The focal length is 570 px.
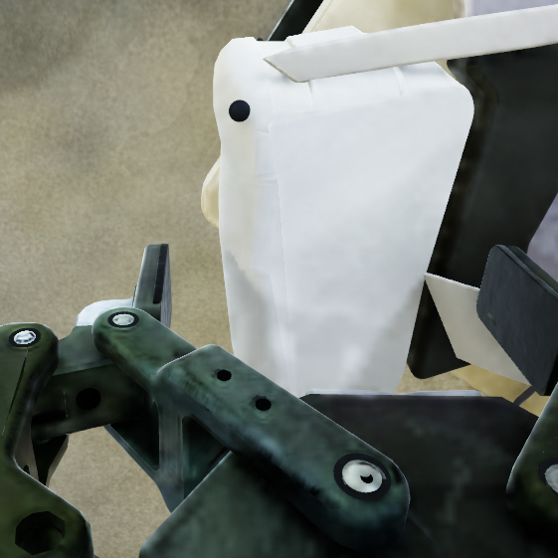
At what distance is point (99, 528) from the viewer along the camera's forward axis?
4.506 ft

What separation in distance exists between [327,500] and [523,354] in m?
0.092

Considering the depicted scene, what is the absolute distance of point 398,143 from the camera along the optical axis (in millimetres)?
170

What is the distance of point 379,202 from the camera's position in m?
0.178

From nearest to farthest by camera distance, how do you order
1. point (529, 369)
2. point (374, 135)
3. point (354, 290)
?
1. point (529, 369)
2. point (374, 135)
3. point (354, 290)

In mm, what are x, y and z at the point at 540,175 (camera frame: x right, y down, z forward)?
(78, -32, 188)

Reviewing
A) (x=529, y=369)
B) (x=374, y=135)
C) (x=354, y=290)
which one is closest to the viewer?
(x=529, y=369)

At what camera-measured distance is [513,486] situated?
0.261 ft

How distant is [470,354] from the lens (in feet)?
0.646

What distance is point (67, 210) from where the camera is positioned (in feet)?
3.318

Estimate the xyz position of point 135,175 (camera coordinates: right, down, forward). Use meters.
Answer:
(-0.261, -0.188, 0.997)

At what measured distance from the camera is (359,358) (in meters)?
0.202

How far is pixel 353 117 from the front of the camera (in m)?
0.166

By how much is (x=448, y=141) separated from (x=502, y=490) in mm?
112

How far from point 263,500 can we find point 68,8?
0.975 m

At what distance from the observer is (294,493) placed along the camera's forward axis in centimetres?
7.5

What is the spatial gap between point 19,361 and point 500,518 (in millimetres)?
77

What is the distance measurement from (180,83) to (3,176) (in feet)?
1.202

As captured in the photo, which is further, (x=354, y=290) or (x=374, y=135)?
(x=354, y=290)

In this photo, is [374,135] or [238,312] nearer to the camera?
[374,135]

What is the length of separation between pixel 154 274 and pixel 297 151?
0.061m

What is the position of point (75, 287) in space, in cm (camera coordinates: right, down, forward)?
(-40.6, 1.8, 108.2)
